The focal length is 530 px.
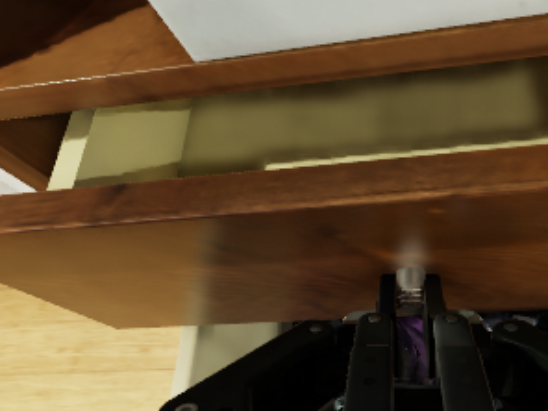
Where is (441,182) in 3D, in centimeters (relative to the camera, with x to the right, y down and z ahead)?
(5.0, -0.7, 15.0)

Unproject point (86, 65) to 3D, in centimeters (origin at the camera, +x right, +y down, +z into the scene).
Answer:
(-6.2, -4.9, 21.1)

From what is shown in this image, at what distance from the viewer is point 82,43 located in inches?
8.56

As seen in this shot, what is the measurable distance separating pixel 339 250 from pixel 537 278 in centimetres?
8.4

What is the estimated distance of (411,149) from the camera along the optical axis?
0.890ft

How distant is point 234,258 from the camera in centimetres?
20.6

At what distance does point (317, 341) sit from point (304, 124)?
0.554 ft

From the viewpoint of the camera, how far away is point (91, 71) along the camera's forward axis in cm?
20.8

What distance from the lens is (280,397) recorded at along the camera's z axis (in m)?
0.154

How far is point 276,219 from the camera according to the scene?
6.78 inches

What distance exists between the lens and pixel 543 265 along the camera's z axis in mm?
184

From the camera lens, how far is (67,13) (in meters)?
0.229

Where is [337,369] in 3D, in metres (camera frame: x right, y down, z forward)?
(0.021, 0.052, 0.164)

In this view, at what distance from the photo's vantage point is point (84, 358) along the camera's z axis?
4.967 ft
